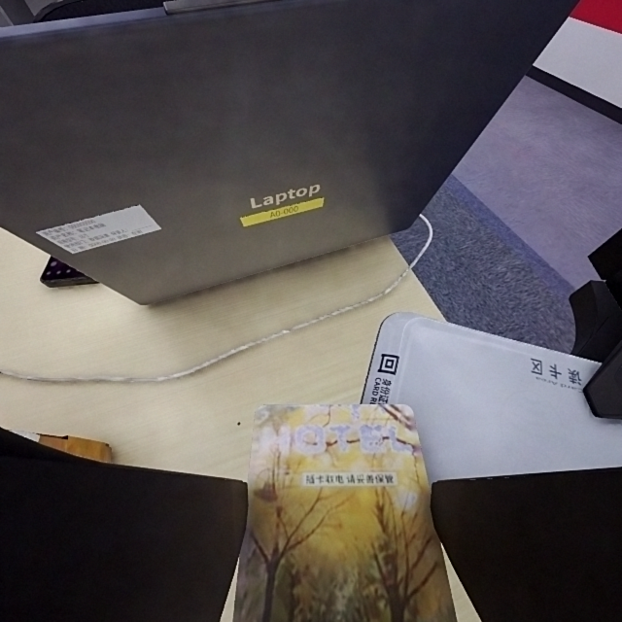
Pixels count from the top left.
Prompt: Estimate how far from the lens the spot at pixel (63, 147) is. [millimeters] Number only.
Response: 133

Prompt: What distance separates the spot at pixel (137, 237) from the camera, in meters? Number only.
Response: 0.209

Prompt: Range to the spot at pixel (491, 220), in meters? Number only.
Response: 1.442

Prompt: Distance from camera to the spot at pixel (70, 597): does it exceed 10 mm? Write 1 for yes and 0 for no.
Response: 1

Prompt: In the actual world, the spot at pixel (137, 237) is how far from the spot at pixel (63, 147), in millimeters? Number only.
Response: 80

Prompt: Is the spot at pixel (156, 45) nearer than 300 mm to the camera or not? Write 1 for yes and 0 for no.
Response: 1

